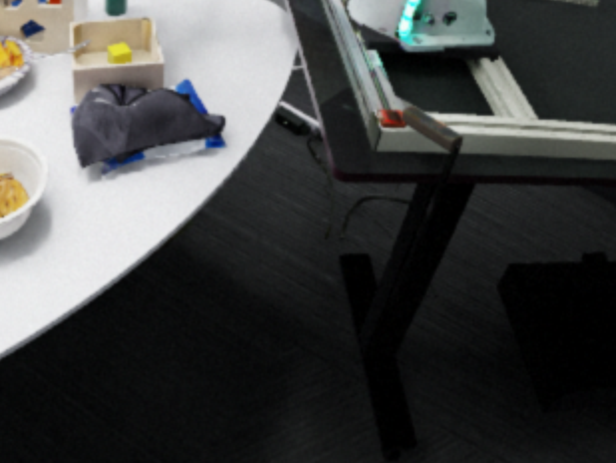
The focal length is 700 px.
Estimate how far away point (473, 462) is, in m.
1.536
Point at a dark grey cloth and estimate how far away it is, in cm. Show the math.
Position in the image: (162, 110)
Edges: (71, 129), (199, 110)
Span in the image = √((199 - 71)² + (129 - 110)²) = 129 px
Actual span ≈ 16.9 cm
Distance = focal length × actual span / span in the image = 700 × 16.9 / 129 = 91.7 cm
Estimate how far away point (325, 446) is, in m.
1.516
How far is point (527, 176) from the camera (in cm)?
85.5
